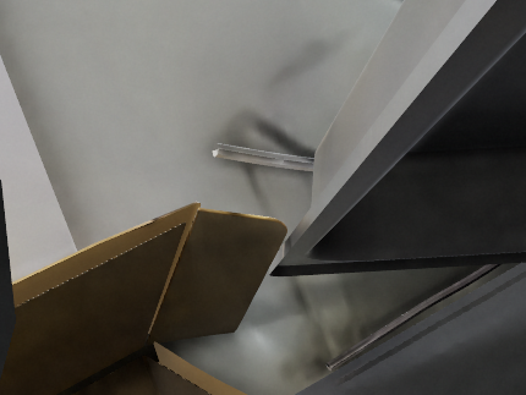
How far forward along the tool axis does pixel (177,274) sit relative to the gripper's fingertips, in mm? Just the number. 262
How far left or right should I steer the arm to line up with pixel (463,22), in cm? right: 3.5
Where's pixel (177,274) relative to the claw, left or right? left
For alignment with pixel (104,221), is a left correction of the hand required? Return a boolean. true
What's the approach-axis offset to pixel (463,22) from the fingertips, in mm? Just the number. 35
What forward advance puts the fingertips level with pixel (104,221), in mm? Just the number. 351
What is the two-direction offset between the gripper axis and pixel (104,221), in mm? left: 69, then down: 220
